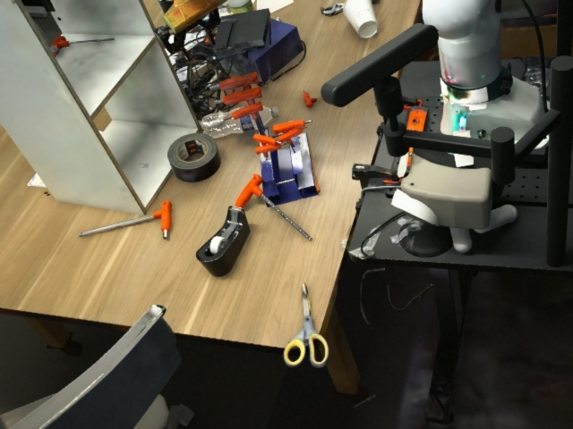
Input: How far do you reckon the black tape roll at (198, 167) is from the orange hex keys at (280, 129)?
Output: 0.8 ft
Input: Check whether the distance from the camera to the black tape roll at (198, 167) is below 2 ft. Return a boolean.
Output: false
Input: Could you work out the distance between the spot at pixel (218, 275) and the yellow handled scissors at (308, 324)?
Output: 0.8 ft
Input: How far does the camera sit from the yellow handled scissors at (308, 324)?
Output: 4.5 ft
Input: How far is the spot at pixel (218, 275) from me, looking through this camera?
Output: 5.0 ft
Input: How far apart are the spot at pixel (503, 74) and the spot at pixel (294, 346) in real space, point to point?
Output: 2.1 ft
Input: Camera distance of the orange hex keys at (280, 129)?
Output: 5.2 ft
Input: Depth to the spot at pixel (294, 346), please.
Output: 4.4 ft
